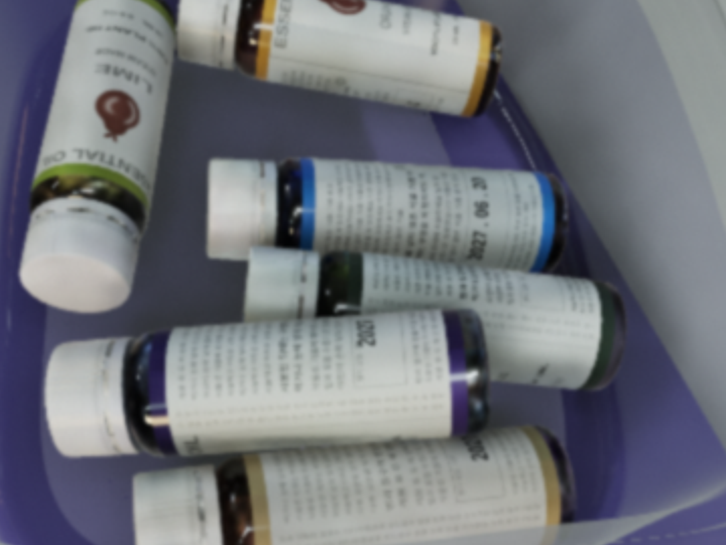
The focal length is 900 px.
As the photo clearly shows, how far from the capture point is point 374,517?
15.1 centimetres

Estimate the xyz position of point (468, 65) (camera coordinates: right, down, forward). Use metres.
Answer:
(0.026, -0.050, 0.221)

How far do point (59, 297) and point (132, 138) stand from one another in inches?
1.42

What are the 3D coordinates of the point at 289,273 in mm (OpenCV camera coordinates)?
(-14, 0, 176)

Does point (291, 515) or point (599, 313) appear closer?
point (291, 515)

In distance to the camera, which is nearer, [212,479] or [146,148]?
[212,479]

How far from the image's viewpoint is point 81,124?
187 millimetres

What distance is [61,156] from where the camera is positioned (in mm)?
183

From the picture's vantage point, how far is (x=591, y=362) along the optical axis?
182mm

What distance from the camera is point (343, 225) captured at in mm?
188

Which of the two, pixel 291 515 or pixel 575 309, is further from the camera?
pixel 575 309

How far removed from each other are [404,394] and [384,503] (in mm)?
19

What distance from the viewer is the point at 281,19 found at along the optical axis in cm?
21.6

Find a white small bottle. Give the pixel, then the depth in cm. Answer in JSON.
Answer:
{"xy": [240, 394], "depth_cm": 15.5}

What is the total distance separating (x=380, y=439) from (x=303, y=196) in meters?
0.054

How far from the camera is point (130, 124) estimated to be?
7.54 inches

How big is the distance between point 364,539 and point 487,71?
0.122 metres

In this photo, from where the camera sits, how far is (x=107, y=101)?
0.191 m
